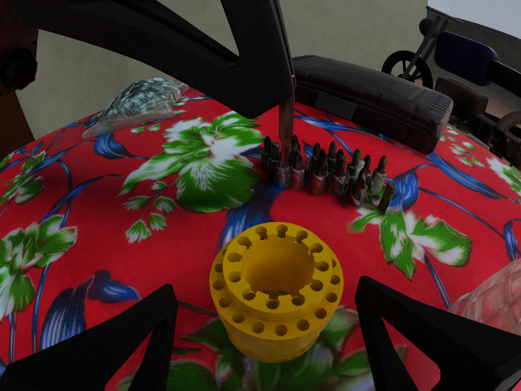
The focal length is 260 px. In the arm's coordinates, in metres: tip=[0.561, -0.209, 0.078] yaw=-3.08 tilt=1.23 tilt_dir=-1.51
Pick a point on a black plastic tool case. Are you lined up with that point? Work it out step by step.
Black plastic tool case: at (327, 86)
Spot straight below the gripper: (267, 312)
Error right in the image ≈ 0.087 m
Error up in the image ≈ 0.243 m
Image right, in the arm's axes = (cos(yaw), sin(yaw)) = (cos(-3.08), sin(-3.08)) = (-0.998, -0.062)
Image up, in the arm's axes = (-sin(yaw), cos(yaw)) = (0.062, -0.998)
Move = error right · image right + error up · image up = 0.087 · (-0.998, -0.062) + 0.243 · (0.062, -0.998) = (-0.072, -0.248) m
New position = tip + move = (0.561, -0.209) + (-0.072, -0.248) = (0.489, -0.457) m
Length of the move = √((-0.072)² + (-0.248)²) = 0.258 m
Lined up (within 0.02 m)? 0.258 ≥ 0.02, so no
